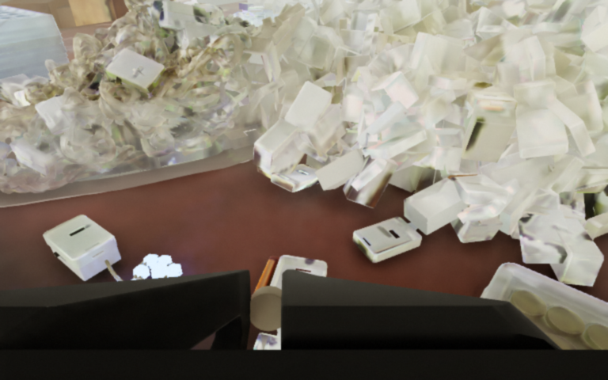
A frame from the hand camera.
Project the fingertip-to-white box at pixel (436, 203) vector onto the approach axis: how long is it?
approximately 7.8 cm

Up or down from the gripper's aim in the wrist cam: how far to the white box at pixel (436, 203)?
up: 0.7 cm

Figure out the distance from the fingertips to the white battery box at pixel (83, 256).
approximately 9.5 cm

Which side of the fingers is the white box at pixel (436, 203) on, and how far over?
right: 7.3 cm

